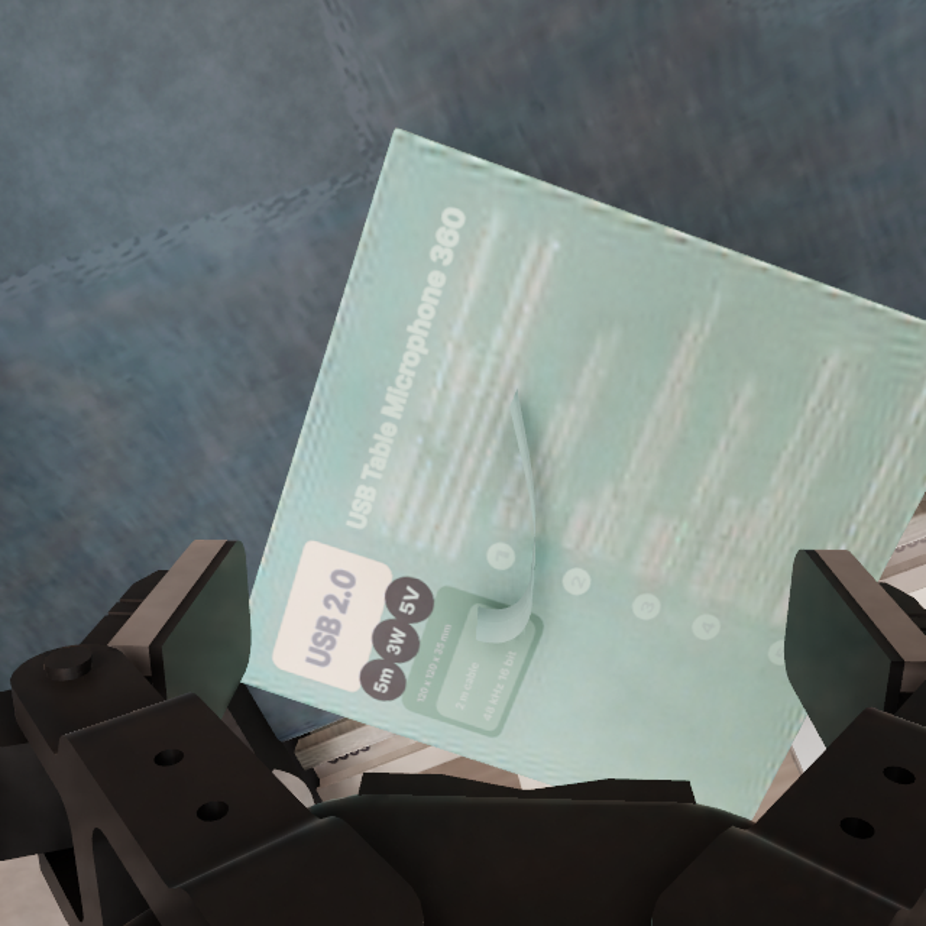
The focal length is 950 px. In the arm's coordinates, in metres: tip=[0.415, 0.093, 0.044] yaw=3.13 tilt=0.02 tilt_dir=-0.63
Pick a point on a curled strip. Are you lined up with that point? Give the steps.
Curled strip: at (492, 622)
Spot straight below the gripper: (517, 429)
Error right in the picture ~ -0.006 m
Error up in the picture ~ -0.052 m
Picture right, in the arm's axes = (cos(yaw), sin(yaw)) = (cos(3.13), sin(3.13)) = (-1.000, 0.012)
Picture up, in the arm's axes = (-sin(yaw), cos(yaw)) = (-0.012, -1.000)
Move = error right * picture right + error up * picture up = -0.006 * (-1.000, 0.012) + (-0.052) * (-0.012, -1.000) = (0.007, 0.052) m
Goal = tip + move = (0.415, 0.093) + (0.007, 0.052) = (0.422, 0.145) m
Length of the move = sqrt(0.007**2 + 0.052**2) = 0.052 m
Lined up (within 0.02 m)? 0.052 >= 0.02, so no
